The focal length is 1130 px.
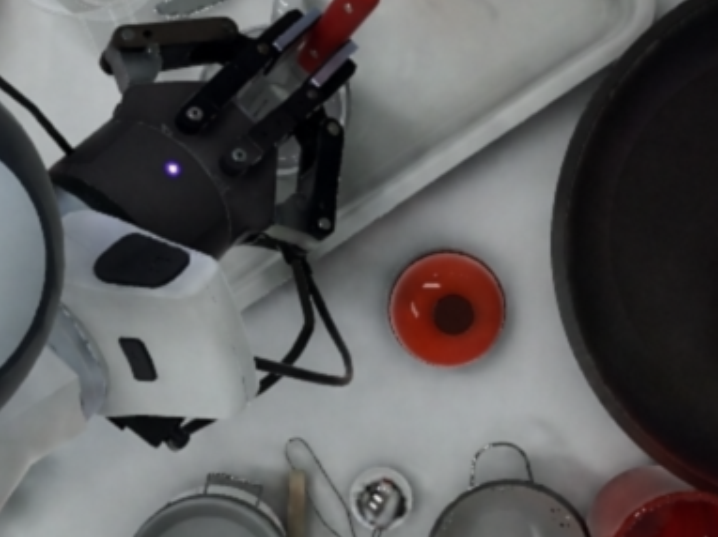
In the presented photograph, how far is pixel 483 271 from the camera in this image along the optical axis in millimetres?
653

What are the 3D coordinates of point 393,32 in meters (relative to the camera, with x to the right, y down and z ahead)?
(0.021, -0.139, 0.659)

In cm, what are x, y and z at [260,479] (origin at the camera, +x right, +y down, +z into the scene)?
(-6.0, 12.8, 69.1)

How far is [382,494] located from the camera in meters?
0.67

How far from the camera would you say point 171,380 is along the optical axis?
39.4cm

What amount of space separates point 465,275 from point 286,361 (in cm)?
11.9

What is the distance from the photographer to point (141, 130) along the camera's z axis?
1.433 ft

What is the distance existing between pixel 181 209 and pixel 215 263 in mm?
61

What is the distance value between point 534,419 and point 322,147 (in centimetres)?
27.1

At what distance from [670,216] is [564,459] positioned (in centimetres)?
15.8

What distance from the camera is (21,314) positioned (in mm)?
270

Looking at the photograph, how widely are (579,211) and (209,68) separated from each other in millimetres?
235

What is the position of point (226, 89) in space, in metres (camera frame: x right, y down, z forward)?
(-0.057, -0.077, 0.481)

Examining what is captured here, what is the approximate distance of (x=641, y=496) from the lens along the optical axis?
63.8cm

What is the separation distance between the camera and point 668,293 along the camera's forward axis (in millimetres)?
679

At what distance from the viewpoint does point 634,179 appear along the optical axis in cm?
67.1

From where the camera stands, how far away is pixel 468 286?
2.108 ft

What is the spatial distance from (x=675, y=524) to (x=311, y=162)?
1.131 feet
